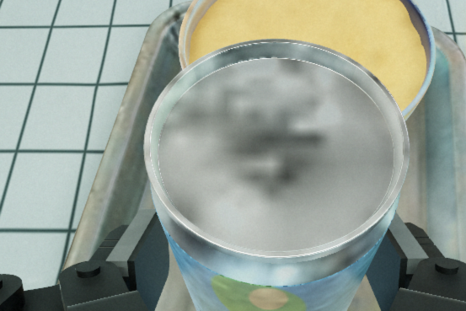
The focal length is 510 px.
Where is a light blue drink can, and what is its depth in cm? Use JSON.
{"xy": [282, 226], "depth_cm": 9.3}
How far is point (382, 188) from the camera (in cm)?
9.7
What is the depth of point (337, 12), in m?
0.26
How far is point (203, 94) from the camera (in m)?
0.11
